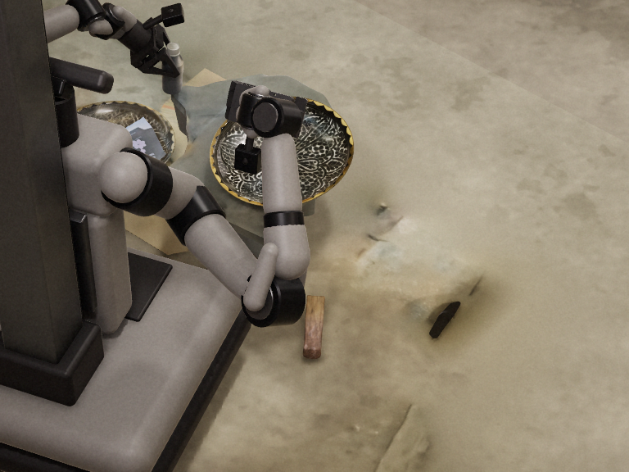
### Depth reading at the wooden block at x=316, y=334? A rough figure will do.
3.0 m.

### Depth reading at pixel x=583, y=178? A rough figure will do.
3.3 m.

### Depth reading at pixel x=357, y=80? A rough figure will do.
3.6 m.

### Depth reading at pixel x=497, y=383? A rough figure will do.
2.9 m.

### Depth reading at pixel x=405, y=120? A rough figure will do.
3.5 m.

